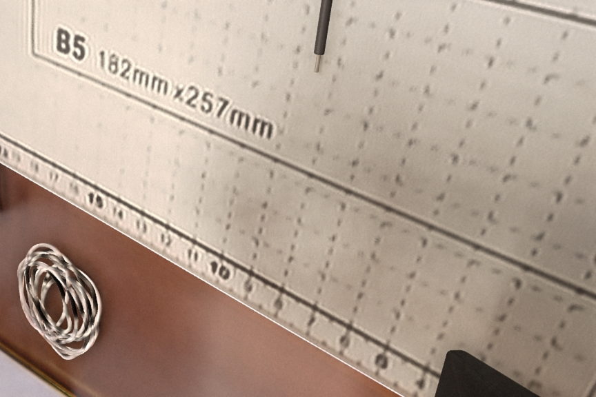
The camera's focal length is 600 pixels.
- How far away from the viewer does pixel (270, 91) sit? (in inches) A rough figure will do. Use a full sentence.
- The distance from the camera to pixel (270, 91) is 6in.
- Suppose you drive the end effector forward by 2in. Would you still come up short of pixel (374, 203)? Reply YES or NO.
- NO
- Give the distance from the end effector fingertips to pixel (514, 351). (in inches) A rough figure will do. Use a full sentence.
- The gap between the jaw tips and pixel (514, 351) is about 3in.
